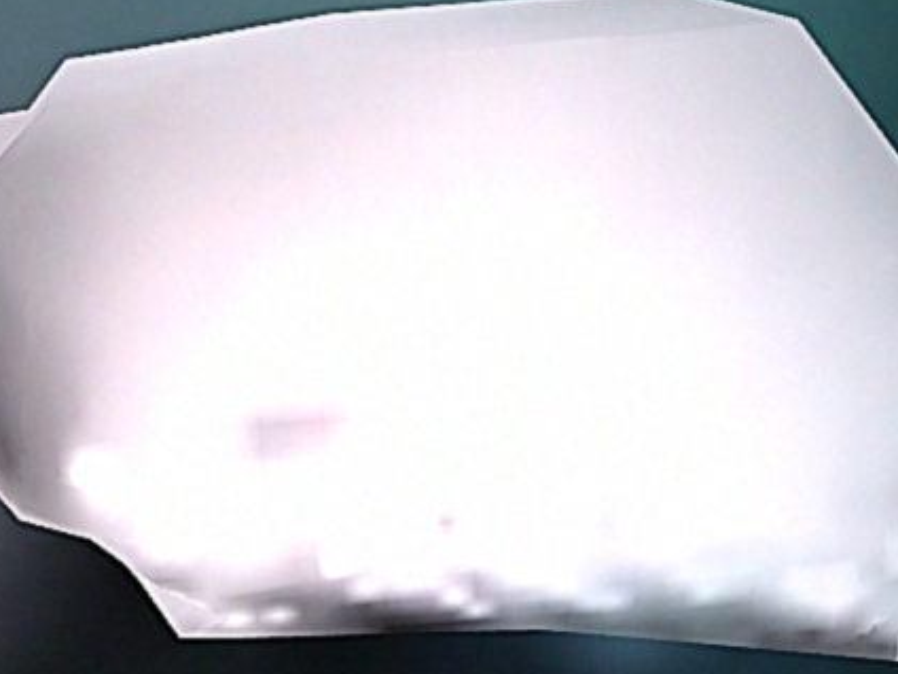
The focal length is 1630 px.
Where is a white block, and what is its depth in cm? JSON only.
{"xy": [356, 276], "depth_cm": 25.4}
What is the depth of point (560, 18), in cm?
28.2
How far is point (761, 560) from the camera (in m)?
0.262
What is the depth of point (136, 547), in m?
0.262
